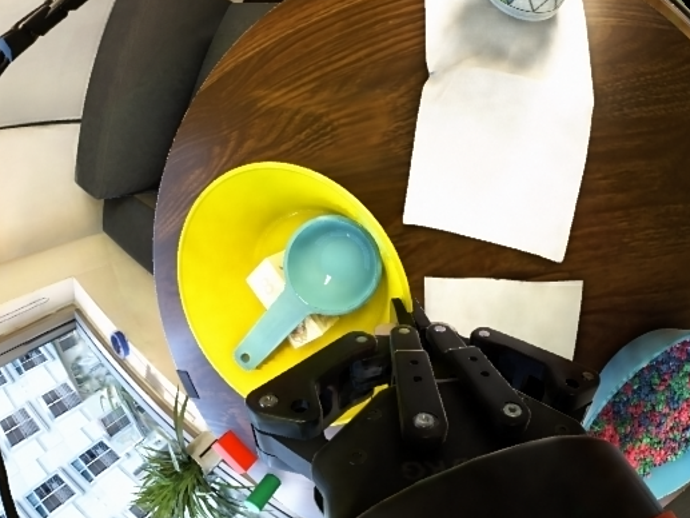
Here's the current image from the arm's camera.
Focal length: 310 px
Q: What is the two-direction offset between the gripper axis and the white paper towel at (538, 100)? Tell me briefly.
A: Shift 94 mm right and 137 mm up.
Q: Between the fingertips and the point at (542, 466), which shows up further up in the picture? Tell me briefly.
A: The fingertips are further up in the picture.
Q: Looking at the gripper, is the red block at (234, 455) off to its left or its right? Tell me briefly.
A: Easy: left.
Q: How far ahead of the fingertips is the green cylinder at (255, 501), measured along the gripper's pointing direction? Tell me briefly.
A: Approx. 79 mm.
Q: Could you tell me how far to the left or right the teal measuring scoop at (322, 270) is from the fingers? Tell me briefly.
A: That's 47 mm left.
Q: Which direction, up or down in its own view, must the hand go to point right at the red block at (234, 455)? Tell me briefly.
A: Down in the wrist-cam view.
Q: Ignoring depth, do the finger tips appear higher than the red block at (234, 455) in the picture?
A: Yes.
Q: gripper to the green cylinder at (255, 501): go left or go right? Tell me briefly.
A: The answer is left.
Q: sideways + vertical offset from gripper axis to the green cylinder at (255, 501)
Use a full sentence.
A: It's 153 mm left and 333 mm down in the gripper's frame.
